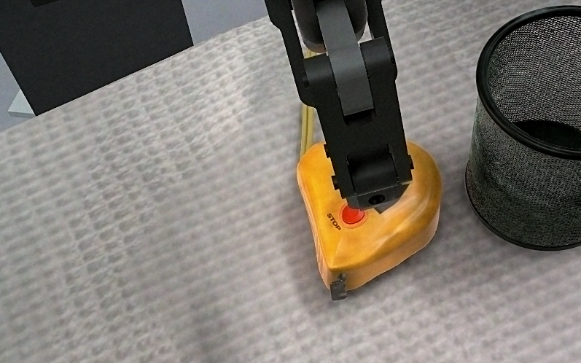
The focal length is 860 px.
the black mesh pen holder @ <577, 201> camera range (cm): 39
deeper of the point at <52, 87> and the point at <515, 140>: point at <52, 87>
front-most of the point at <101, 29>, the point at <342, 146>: point at <342, 146>
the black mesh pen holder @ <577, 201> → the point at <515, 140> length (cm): 5
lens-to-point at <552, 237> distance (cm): 42
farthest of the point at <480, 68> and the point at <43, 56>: point at <43, 56>
